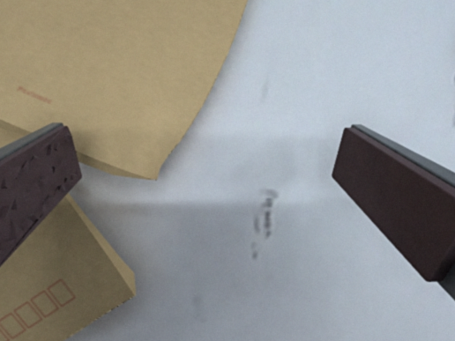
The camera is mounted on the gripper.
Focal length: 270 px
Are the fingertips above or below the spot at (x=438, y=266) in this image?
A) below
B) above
B
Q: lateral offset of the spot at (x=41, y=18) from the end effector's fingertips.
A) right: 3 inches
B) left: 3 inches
B
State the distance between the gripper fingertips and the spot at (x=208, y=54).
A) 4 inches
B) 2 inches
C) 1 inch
B
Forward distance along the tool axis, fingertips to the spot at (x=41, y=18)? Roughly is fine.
2 inches
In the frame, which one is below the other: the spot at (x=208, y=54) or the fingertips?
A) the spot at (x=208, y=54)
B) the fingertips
B
